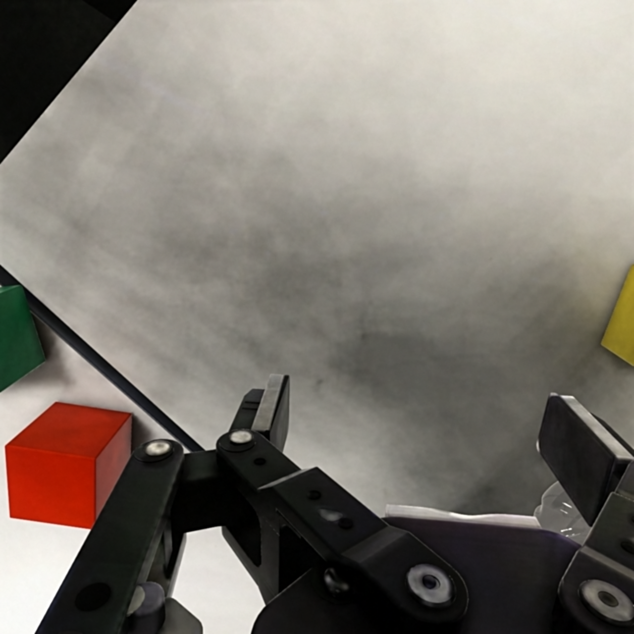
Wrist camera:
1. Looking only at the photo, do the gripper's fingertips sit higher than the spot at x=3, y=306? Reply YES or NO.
NO
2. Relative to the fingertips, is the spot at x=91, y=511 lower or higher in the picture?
lower
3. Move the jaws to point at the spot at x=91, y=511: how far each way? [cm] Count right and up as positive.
(-16.5, -10.7)
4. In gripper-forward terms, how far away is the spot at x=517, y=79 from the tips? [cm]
10.9
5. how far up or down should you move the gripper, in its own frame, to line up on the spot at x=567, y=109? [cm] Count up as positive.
10.7
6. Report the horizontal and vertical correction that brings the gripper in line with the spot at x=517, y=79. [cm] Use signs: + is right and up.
(6.0, 12.0)
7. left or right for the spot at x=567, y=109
right
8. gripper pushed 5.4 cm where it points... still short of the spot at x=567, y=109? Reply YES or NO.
YES
